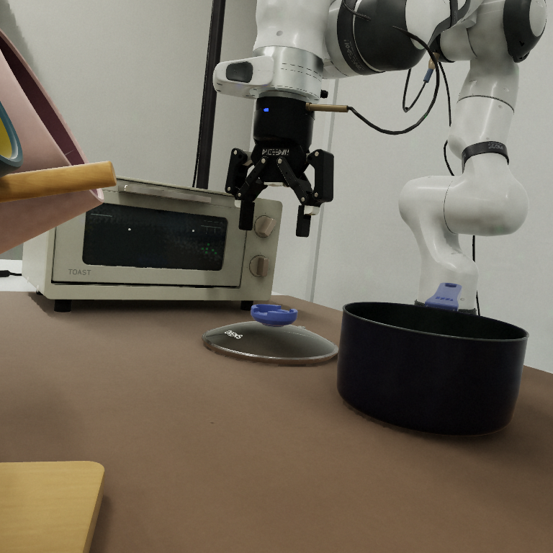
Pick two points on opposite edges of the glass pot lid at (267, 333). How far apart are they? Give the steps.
True size ≈ 14.7 cm
Edges: (211, 329), (324, 338)
Size in pixels = √((324 − 211)² + (338 − 329)²) = 113 px
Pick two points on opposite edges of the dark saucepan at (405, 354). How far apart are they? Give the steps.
True size ≈ 15.5 cm
Edges: (339, 347), (522, 367)
Size in pixels = √((522 − 339)² + (367 − 347)²) = 184 px
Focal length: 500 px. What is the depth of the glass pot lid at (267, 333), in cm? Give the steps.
Distance = focal length × true size ÷ size in pixels = 500 × 14.7 ÷ 113 = 65.0 cm
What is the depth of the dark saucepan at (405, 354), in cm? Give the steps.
Distance = focal length × true size ÷ size in pixels = 500 × 15.5 ÷ 184 = 42.1 cm
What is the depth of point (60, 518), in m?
0.217
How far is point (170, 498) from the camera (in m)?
0.269
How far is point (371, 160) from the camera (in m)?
1.900
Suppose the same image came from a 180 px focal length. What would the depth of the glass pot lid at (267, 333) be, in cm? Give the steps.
Distance = focal length × true size ÷ size in pixels = 180 × 14.7 ÷ 113 = 23.4 cm
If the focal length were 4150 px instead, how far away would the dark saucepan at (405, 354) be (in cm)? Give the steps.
Distance = focal length × true size ÷ size in pixels = 4150 × 15.5 ÷ 184 = 349.6 cm
